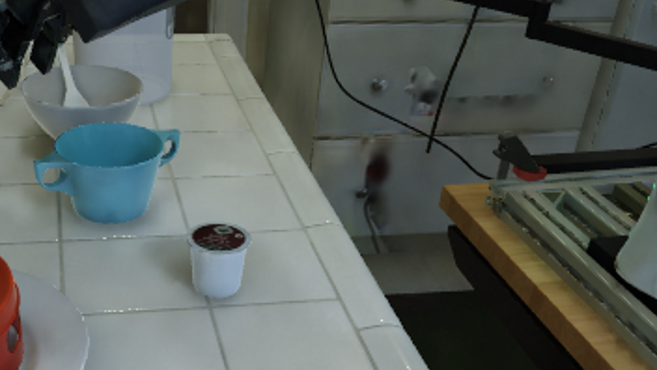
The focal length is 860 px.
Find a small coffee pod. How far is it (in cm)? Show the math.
Position in the image: (224, 243)
Edge pixels: (219, 222), (219, 296)
Size in pixels = 296 - 222 = 74 px
Actual size ~ 5.9 cm
Distance = focal length * actual size / size in pixels = 860 * 5.9 / 74 = 68.6 cm
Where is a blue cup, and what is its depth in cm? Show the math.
Position in the image: (112, 156)
Edge pixels: (33, 164), (156, 178)
Size in pixels = sqrt((156 - 33)**2 + (178 - 164)**2) = 124 px
Actual size ~ 10.7 cm
Distance = focal length * actual size / size in pixels = 860 * 10.7 / 124 = 74.2 cm
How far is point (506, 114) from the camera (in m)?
2.303
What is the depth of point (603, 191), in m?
1.064
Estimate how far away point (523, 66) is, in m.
2.234
